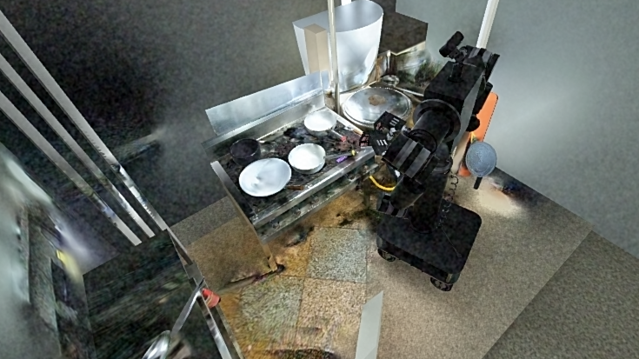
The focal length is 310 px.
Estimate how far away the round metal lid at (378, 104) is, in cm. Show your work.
Real size ≈ 51.1 cm
Edges: (346, 111), (406, 98)
Apparent size = √((406 − 346)² + (111 − 98)²) = 61 px
Distance = focal length × real size ÷ apparent size = 310 × 51.1 ÷ 61 = 259.7 cm
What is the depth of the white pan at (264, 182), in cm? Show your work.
Real size ≈ 32.5 cm
Edges: (239, 181), (291, 173)
Apparent size = √((291 − 239)² + (181 − 173)²) = 53 px
Distance = focal length × real size ÷ apparent size = 310 × 32.5 ÷ 53 = 190.1 cm
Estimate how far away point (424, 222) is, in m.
2.070
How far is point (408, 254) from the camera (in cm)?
219.2
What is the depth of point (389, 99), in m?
2.592
